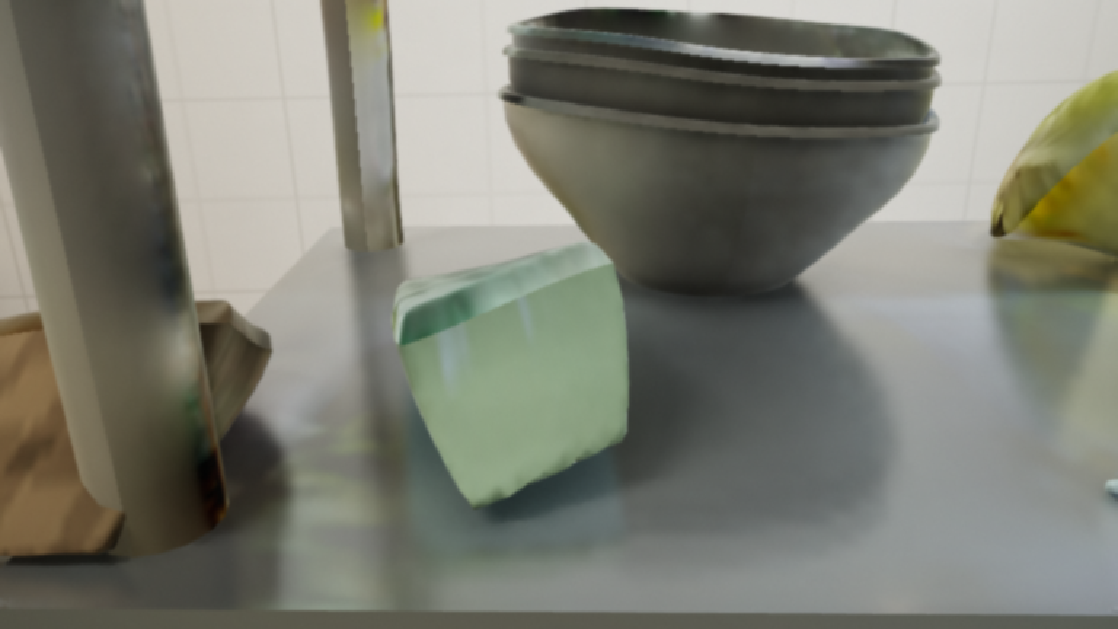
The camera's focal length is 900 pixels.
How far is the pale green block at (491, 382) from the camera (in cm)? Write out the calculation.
Physical size ≈ 5.4 cm
Endpoints: (414, 399), (627, 353)
Size in pixels = √((627 − 414)² + (399 − 353)²) = 218 px
Distance = focal length × physical size ÷ size in pixels = 900 × 5.4 ÷ 218 = 22.3 cm
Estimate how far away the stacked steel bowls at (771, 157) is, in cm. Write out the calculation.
Physical size ≈ 14.8 cm
Endpoints: (514, 142), (918, 166)
Size in pixels = √((918 − 514)² + (166 − 142)²) = 405 px
Distance = focal length × physical size ÷ size in pixels = 900 × 14.8 ÷ 405 = 32.9 cm
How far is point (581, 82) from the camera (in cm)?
31.1
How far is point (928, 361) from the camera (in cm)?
29.4
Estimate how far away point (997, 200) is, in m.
0.414
